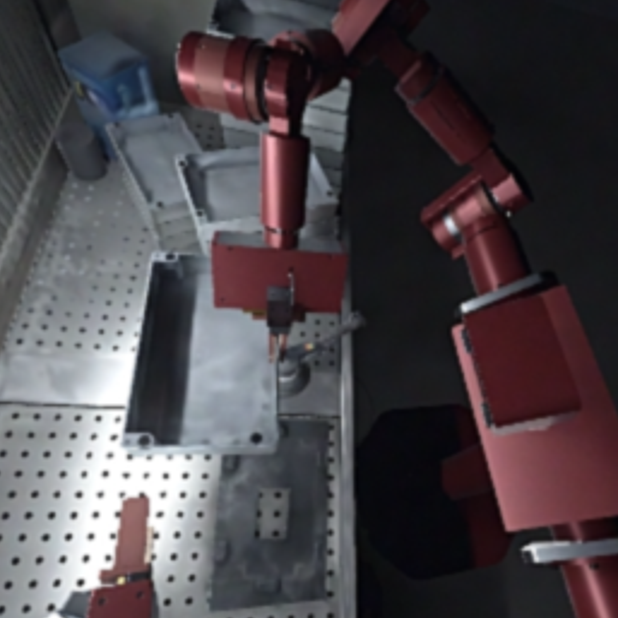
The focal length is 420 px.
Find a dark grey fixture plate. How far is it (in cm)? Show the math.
Location: (246, 585)
Edge pixels: (216, 514), (326, 517)
Span in pixels = √((326 - 216)² + (517 - 514)²) = 110 px
Actual span ≈ 20.6 cm
Depth = focal length × actual span / span in pixels = 420 × 20.6 / 110 = 78.7 cm
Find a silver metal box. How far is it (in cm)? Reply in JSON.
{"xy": [234, 393], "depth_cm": 51.8}
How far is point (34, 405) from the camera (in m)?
0.821
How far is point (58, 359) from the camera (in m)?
0.837
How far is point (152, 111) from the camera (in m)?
1.011
